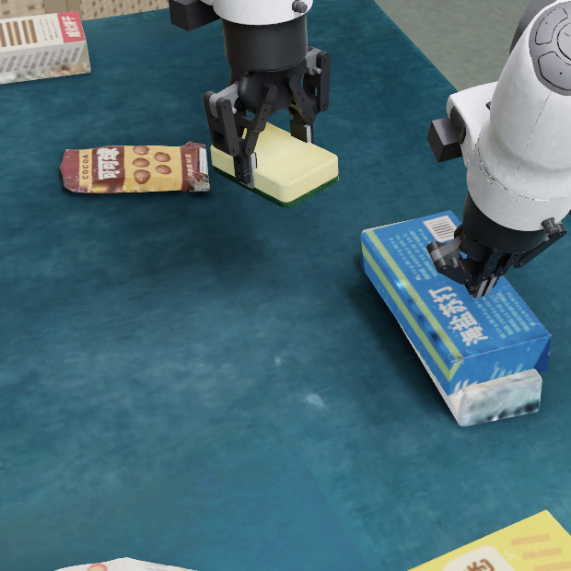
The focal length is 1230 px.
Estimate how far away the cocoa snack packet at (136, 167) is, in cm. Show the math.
Real size: about 17.2 cm
Edges: (60, 169), (208, 166)
Size in pixels = sqrt((208 - 60)^2 + (169 - 166)^2) = 148 px
Distance = focal length * real size / size in pixels = 1230 * 17.2 / 148 = 142.9 cm
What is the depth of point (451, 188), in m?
1.435
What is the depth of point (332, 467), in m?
1.070
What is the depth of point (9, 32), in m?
1.661
